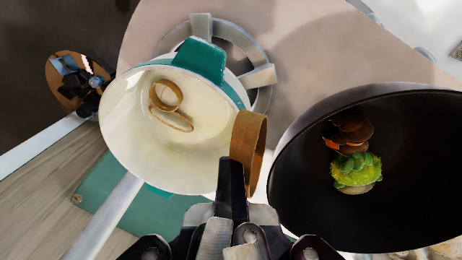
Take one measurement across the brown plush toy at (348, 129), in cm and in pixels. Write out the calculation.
Actual size ~ 3.9 cm
Opposite edges: (340, 154), (354, 114)
Size in the image = sqrt((354 - 340)**2 + (154 - 114)**2) = 42 px
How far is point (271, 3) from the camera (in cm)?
17.9
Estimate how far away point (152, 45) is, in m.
0.213
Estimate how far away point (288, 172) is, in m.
0.222
